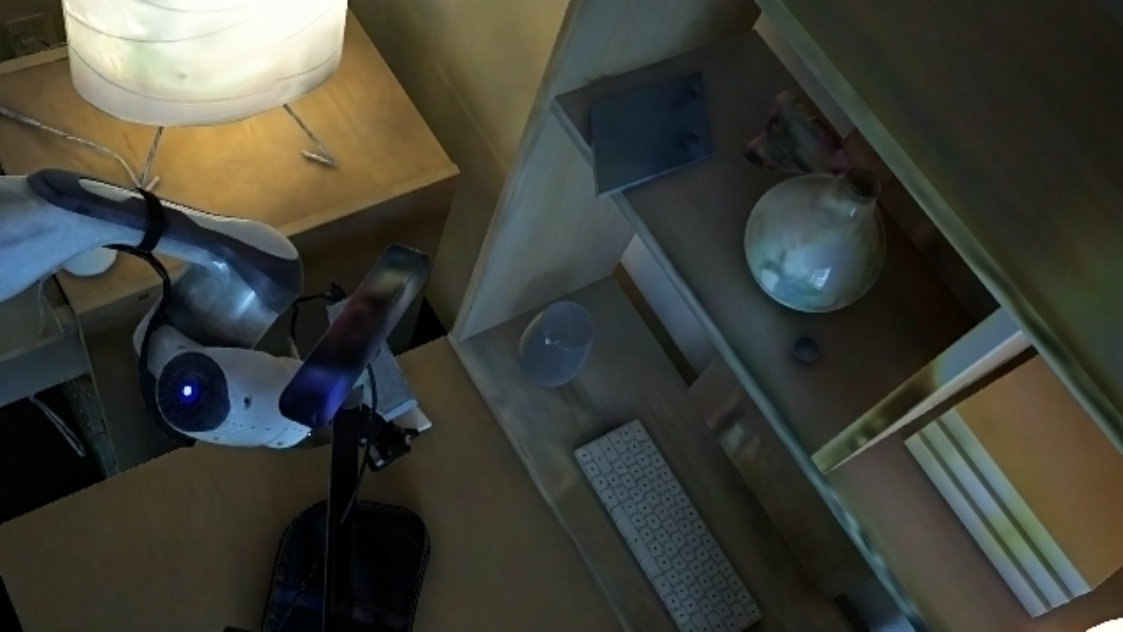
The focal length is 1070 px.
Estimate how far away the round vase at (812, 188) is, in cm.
83.8
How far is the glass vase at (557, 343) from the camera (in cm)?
129.8
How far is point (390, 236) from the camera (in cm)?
157.1
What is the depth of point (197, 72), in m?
1.25
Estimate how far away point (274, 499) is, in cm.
119.5
